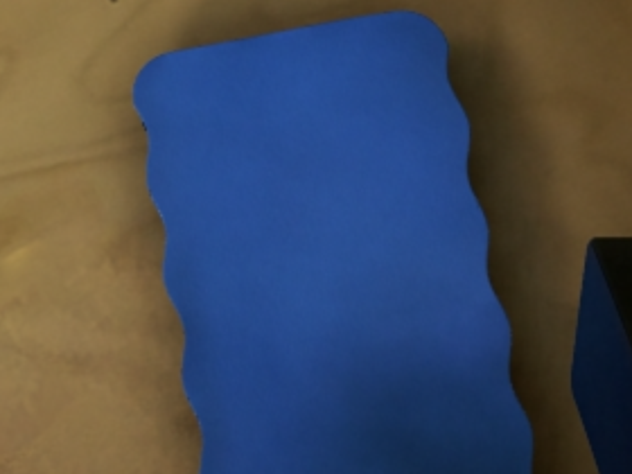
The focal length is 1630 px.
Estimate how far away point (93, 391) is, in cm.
27.9
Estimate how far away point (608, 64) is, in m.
0.284
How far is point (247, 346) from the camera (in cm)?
25.7
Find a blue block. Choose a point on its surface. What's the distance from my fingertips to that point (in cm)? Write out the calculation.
Where the fingertips would meet: at (242, 266), depth ≈ 19.1 cm
Blue block: at (407, 405), depth ≈ 25.4 cm
Forward = object depth - fingertip depth = 25.4 - 19.1 = 6.3 cm
Right of the fingertips ≈ 2.7 cm
Down from the fingertips ≈ 2.7 cm
Distance = √(forward² + right² + down²) = √(6.3² + 2.7² + 2.7²) = 7.4 cm
